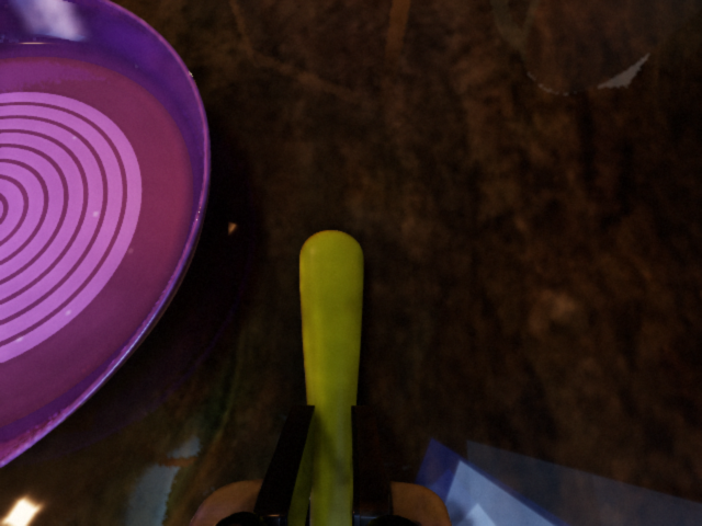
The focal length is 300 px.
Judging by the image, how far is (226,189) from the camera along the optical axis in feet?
0.396

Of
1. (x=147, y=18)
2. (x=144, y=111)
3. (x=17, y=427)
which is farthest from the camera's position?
(x=147, y=18)

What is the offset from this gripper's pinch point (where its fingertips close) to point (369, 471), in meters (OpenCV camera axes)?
(0.010, -0.008, -0.027)

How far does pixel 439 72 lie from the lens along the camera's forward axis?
0.462 ft

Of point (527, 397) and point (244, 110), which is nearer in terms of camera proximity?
point (527, 397)

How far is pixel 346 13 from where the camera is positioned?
15.1cm

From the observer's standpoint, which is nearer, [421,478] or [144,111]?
[421,478]

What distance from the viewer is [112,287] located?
10.4 cm

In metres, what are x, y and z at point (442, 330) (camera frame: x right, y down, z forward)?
(0.033, 0.024, 0.107)

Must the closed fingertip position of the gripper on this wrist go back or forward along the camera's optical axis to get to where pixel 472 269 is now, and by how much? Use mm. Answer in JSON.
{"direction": "forward", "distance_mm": 21}

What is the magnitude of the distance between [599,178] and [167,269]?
0.177 meters

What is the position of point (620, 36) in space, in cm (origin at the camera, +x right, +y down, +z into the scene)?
(13.7, -11.5, 15.0)

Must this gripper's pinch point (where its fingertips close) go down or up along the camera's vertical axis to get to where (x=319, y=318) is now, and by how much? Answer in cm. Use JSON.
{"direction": "up", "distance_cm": 3.6}

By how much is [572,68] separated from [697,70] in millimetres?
62

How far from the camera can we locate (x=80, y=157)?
11.7 cm

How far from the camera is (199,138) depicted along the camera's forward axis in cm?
11.7

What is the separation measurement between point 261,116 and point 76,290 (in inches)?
3.84

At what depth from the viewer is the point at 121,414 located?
0.097 m

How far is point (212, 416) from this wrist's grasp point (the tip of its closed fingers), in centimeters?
4.0

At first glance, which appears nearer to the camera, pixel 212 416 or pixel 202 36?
pixel 212 416

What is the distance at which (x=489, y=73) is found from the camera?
0.464ft

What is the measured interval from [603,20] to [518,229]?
0.439ft

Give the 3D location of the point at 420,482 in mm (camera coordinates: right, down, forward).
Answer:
(22, 69, 93)

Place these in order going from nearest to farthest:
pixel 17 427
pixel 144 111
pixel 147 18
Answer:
pixel 17 427 < pixel 144 111 < pixel 147 18

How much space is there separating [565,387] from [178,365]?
133 mm

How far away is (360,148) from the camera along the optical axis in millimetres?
128

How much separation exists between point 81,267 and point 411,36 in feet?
0.574
